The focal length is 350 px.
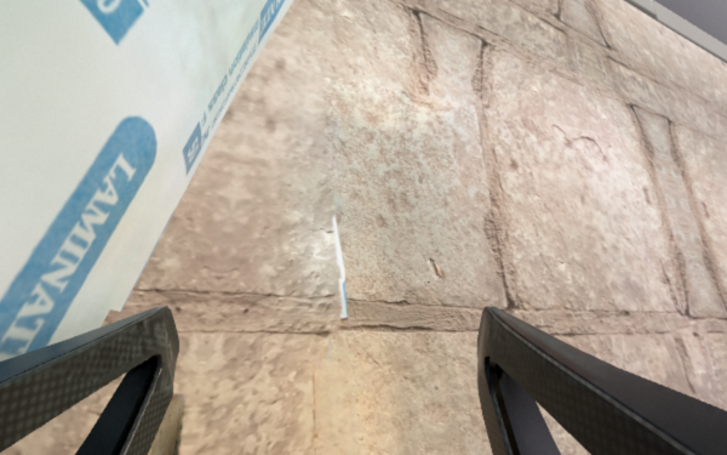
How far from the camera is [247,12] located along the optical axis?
0.394 ft

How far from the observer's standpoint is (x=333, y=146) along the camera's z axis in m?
0.66

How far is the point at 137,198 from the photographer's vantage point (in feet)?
0.28

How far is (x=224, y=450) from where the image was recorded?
0.44 meters

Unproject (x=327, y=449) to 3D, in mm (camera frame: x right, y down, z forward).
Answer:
(-51, 313, 493)

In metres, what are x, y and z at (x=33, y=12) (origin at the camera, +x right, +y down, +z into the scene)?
(-0.055, -0.035, 0.057)

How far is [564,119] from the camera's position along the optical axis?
3.475 feet

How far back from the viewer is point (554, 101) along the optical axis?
1.07 metres

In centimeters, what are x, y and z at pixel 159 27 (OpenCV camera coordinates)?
(-4.8, -4.7, 8.1)

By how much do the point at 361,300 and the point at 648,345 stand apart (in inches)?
32.50

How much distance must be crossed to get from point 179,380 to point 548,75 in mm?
1233

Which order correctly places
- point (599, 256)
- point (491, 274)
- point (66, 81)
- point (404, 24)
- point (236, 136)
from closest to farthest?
point (66, 81)
point (236, 136)
point (491, 274)
point (404, 24)
point (599, 256)

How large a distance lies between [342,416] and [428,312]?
0.23 m

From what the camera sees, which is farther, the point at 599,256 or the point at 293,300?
the point at 599,256

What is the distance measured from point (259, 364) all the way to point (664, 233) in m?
1.26

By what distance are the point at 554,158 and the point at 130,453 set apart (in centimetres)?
109.3

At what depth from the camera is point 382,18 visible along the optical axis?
83.8cm

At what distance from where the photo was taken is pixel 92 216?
0.237ft

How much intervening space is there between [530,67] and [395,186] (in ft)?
2.30

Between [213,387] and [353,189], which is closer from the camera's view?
[213,387]

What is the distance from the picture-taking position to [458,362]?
63.2cm

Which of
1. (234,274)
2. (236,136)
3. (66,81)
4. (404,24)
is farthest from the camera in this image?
(404,24)
